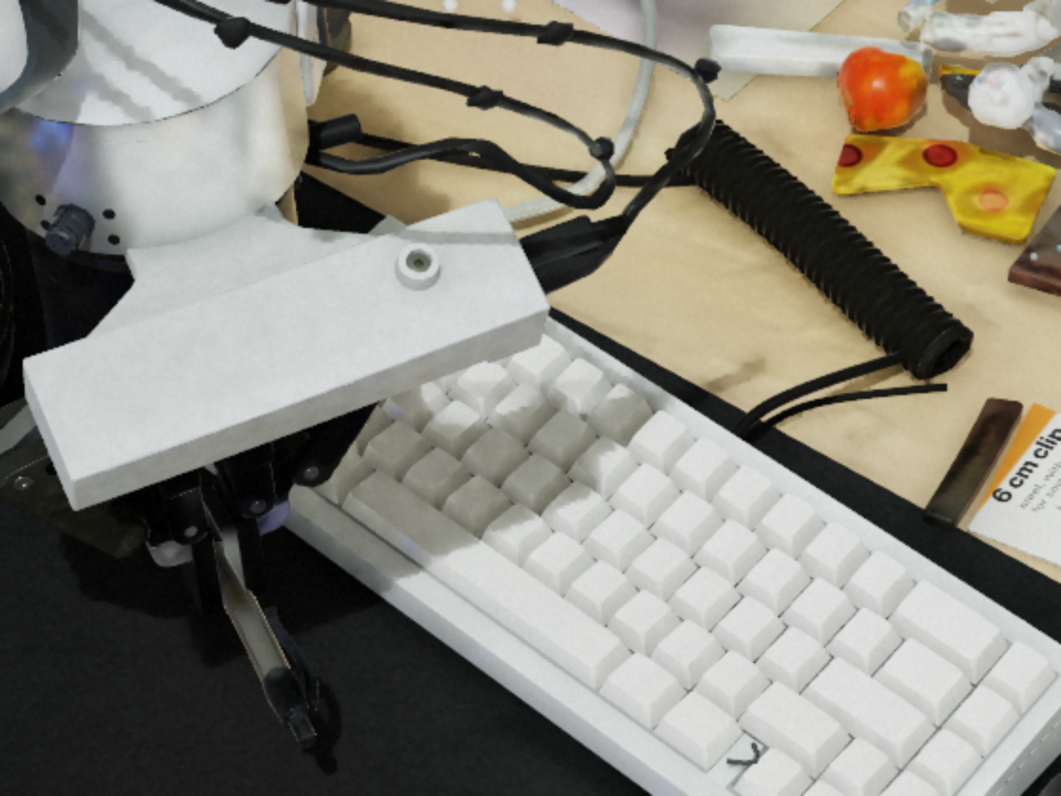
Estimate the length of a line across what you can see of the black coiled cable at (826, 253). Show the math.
Real size ≈ 2.6 cm
Edges: (806, 276), (852, 224)
Size in pixels = √((852 − 806)² + (276 − 224)²) = 69 px
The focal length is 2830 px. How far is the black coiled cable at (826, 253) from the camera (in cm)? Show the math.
Distance = focal length × real size / size in pixels = 2830 × 2.6 / 69 = 106.6 cm
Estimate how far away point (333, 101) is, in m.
1.155
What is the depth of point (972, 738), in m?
0.884
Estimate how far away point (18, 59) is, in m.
0.674
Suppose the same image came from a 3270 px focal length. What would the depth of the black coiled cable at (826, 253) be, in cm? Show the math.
Distance = focal length × real size / size in pixels = 3270 × 2.6 / 69 = 123.2 cm
